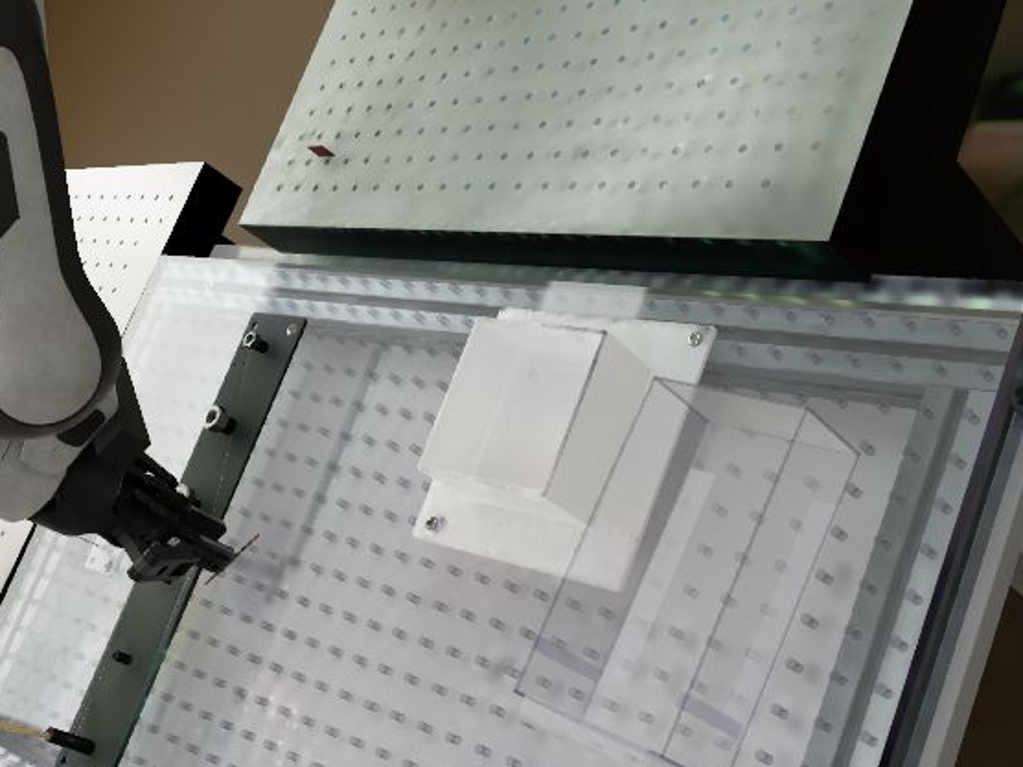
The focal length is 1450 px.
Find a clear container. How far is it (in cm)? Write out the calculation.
Location: (661, 681)
Endpoints: (610, 761), (758, 397)
Size in the image = sqrt((758 - 610)^2 + (761 - 397)^2) = 393 px
True size: about 21.0 cm
Distance from the camera = focal length * true size / size in the image = 1450 * 21.0 / 393 = 77.5 cm
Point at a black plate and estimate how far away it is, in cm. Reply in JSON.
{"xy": [149, 607], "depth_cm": 112.6}
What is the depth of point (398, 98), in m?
1.17
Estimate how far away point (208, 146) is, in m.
2.89
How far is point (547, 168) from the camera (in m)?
1.01
